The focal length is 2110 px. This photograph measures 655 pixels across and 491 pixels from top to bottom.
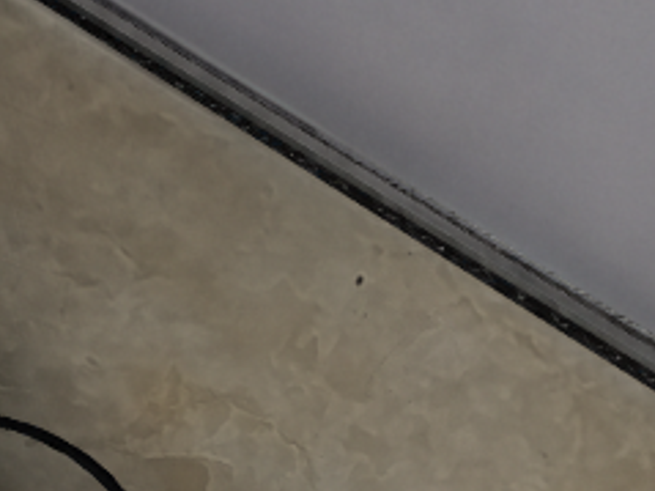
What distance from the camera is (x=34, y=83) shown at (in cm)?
116.6

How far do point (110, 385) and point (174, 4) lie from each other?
0.739 ft

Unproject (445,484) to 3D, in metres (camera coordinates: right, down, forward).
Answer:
(0.063, 0.127, 1.126)

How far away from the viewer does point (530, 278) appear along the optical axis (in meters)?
1.203

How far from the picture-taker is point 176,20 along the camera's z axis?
1.198m

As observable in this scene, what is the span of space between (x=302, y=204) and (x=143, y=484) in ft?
0.611

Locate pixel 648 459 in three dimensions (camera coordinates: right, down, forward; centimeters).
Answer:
(17.6, 11.7, 115.8)

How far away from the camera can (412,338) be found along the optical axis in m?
1.155

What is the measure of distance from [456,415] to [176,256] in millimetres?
174

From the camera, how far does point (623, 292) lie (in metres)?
1.189

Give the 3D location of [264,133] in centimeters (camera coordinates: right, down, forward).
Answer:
(-3.7, -6.6, 122.7)

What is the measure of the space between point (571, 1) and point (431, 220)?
0.232 meters

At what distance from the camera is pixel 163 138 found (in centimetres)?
117.0

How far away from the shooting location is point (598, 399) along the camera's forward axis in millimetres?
1166

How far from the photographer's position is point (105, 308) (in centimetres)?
112.3

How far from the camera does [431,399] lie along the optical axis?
3.752 feet
